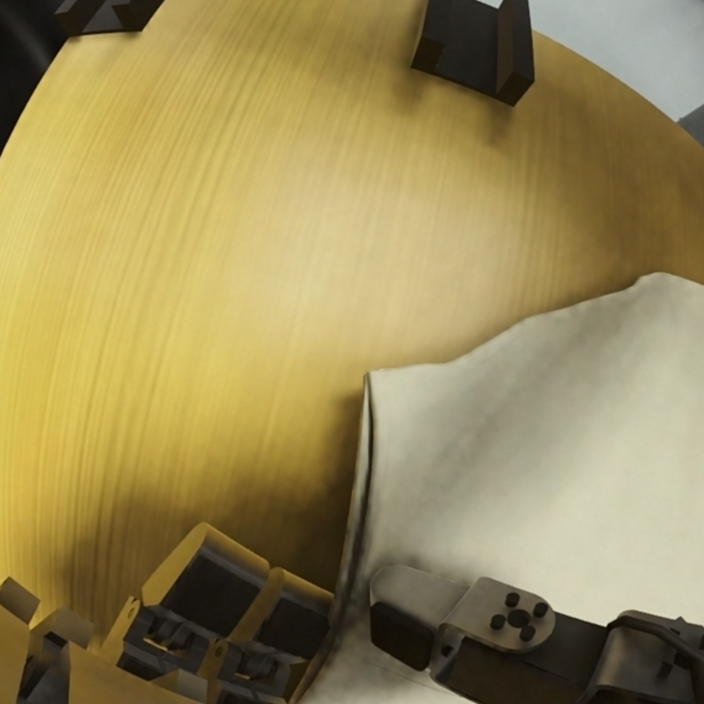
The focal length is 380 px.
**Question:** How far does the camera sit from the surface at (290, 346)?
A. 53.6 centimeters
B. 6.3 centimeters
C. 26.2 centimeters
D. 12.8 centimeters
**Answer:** D

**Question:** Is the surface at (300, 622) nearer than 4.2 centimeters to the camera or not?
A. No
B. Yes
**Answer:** A

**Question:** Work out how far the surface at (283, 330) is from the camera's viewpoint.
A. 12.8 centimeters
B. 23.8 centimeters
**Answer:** A

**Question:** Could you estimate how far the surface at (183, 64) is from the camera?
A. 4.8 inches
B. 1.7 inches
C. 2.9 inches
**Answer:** A

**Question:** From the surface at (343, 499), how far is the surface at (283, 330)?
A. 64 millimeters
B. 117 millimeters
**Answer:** A

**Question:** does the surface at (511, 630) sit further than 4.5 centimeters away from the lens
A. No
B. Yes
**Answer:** B

